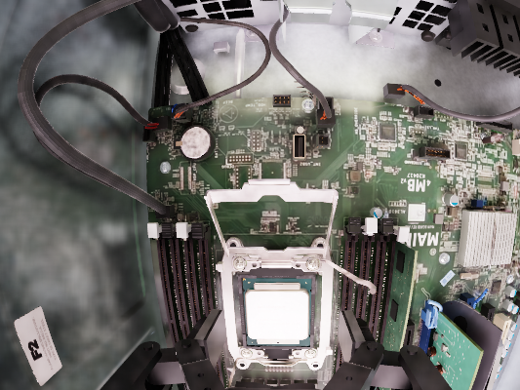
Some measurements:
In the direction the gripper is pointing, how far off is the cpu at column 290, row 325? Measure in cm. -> ~1.4 cm.
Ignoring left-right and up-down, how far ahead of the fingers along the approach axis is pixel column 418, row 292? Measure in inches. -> ~0.9 in.
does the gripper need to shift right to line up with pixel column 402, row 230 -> Yep.
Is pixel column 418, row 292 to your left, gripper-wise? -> Nope.
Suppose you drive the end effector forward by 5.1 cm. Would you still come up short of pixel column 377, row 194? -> Nope.
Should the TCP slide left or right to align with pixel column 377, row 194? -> Right.
